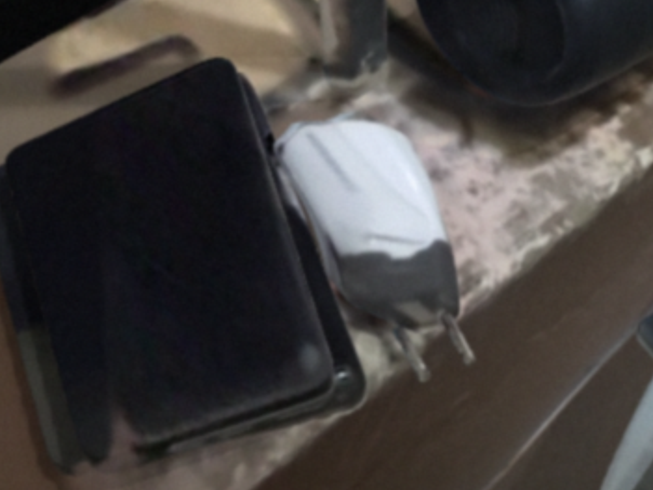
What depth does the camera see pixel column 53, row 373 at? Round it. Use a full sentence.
As far as I can tell, pixel column 53, row 373 is 30 centimeters from the camera.
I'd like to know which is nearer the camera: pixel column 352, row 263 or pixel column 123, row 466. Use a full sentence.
Between pixel column 123, row 466 and pixel column 352, row 263, the nearer to the camera turns out to be pixel column 123, row 466.
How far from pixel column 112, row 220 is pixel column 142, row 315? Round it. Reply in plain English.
Straight-line distance, pixel column 142, row 315 to pixel column 112, row 220: 5 centimeters.
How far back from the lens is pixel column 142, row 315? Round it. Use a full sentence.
Pixel column 142, row 315 appears at a camera distance of 30 centimeters.
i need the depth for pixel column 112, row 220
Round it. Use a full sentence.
Looking through the camera, pixel column 112, row 220 is about 33 centimeters away.
